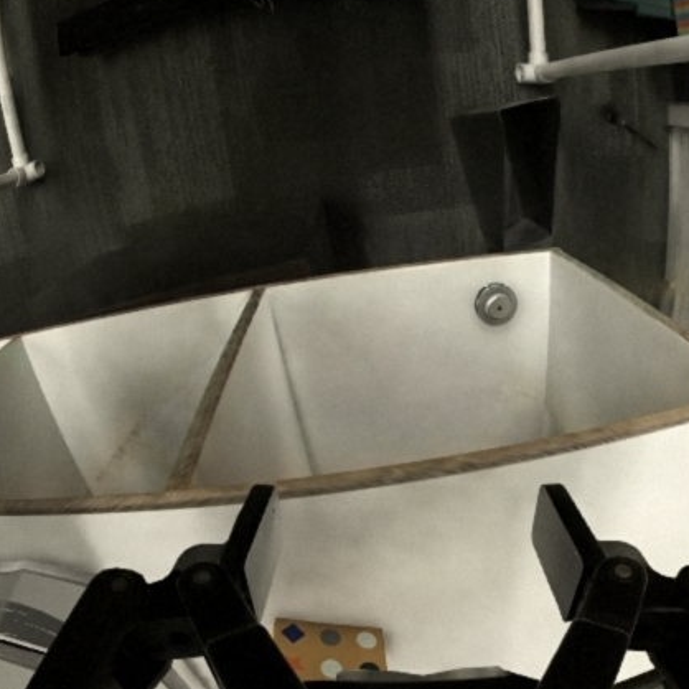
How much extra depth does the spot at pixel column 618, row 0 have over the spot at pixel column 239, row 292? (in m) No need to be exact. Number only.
0.14
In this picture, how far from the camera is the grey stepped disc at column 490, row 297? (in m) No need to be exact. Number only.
0.46
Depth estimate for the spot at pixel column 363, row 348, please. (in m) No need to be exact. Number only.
0.49
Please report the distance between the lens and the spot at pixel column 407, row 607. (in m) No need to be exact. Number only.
0.22
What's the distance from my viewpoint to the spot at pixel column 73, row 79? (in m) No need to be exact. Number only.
0.82
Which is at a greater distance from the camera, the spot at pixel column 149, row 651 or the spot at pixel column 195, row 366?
spot at pixel column 195, row 366
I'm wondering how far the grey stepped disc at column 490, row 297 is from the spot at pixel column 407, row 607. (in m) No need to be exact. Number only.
0.32
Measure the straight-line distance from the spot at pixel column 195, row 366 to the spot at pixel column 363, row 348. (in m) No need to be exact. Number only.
0.18
